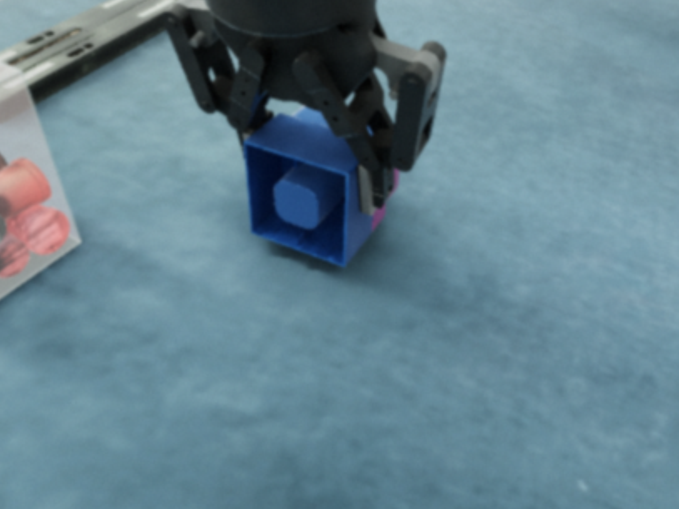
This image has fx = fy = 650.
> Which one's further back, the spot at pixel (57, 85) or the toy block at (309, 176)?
spot at pixel (57, 85)
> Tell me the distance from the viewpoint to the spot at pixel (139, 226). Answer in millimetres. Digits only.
409
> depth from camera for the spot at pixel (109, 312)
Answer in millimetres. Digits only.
357
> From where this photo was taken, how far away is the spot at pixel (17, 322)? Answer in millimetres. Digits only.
352
